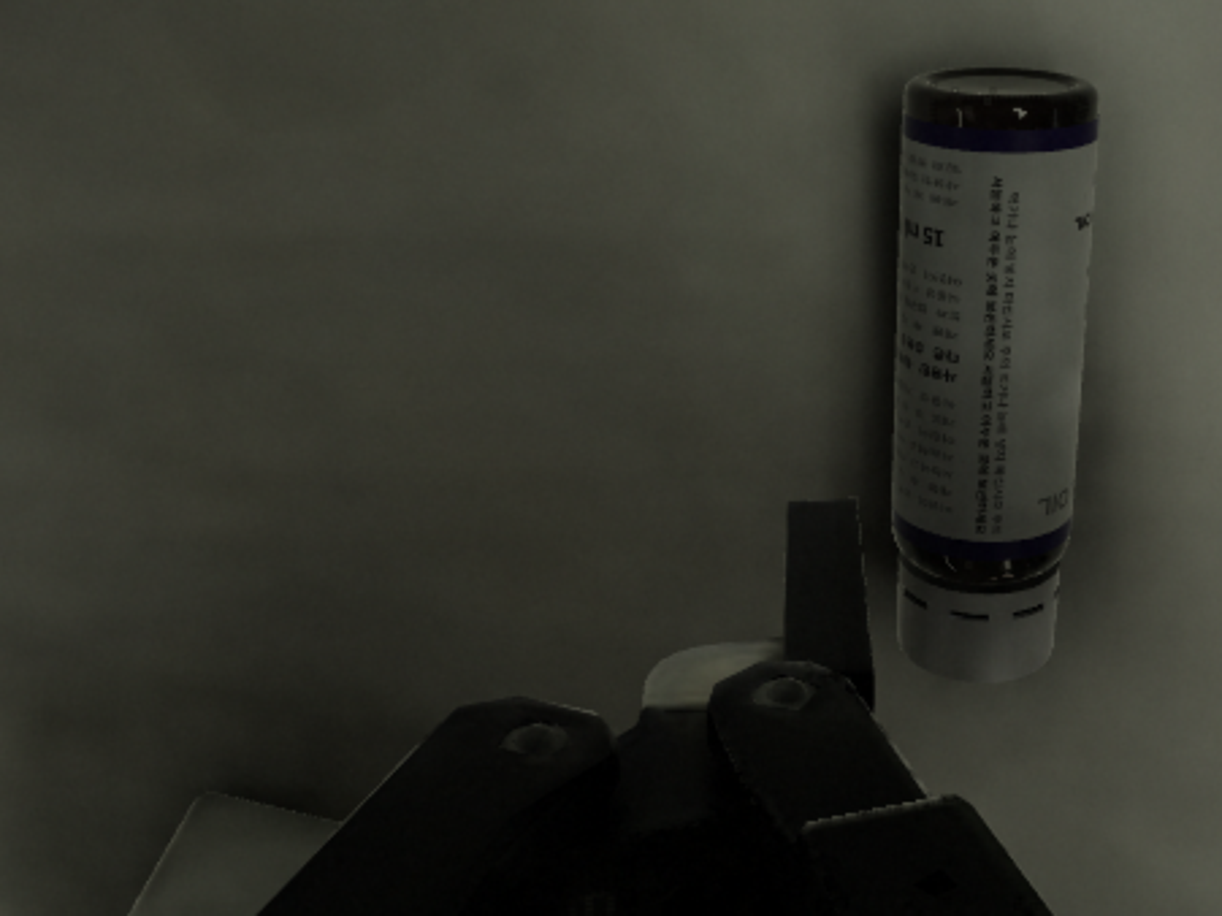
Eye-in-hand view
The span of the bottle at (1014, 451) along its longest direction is 6.5 centimetres.
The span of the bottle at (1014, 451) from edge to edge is 2.3 centimetres.
